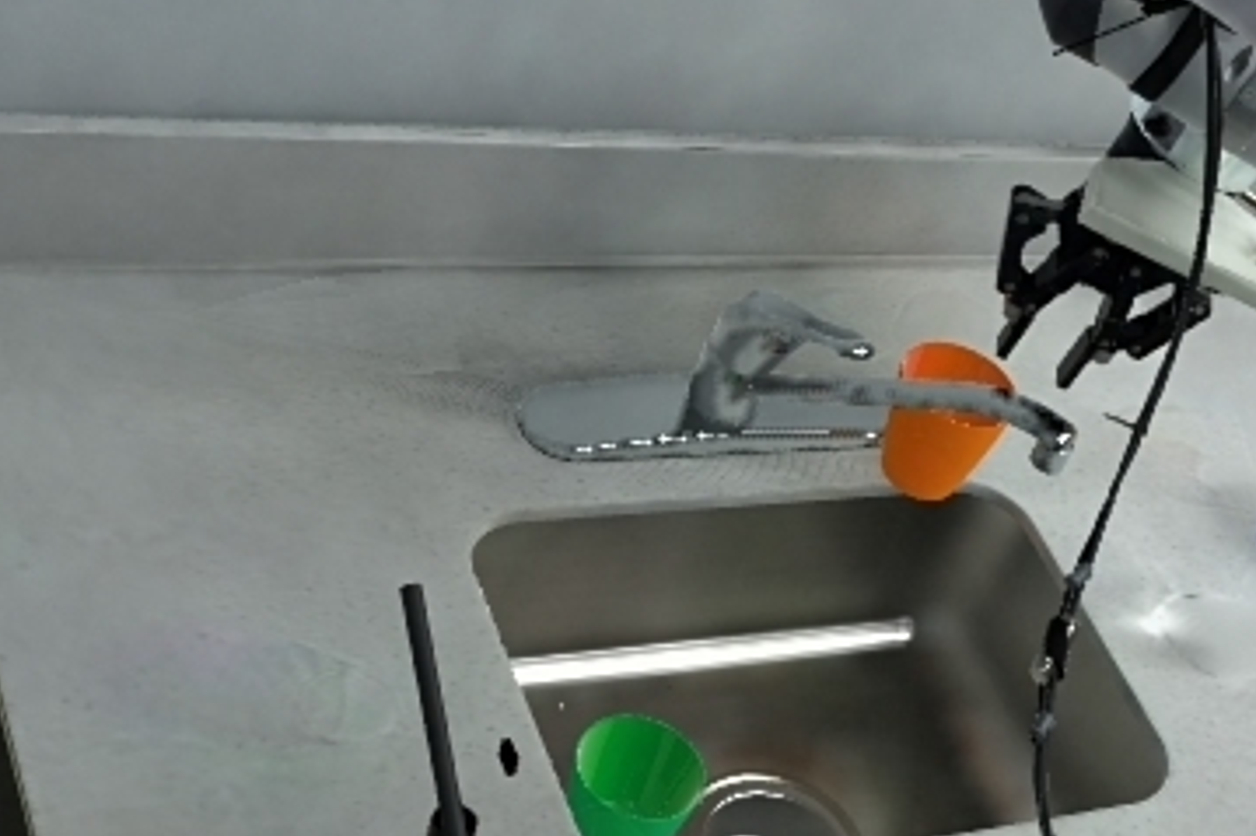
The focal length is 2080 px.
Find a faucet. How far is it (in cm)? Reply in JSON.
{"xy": [736, 424], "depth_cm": 128.7}
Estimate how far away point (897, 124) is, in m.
1.409
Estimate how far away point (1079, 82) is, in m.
1.450
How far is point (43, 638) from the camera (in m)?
1.031
